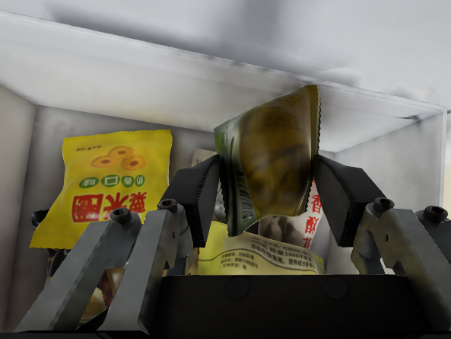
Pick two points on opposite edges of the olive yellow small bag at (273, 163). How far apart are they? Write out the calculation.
Real size: about 5.3 cm
Opposite edges: (265, 102), (281, 215)
Size in pixels = sqrt((281 - 265)^2 + (215 - 102)^2) = 114 px
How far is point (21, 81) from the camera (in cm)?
16.4
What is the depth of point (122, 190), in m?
0.177
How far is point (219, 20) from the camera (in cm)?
20.1
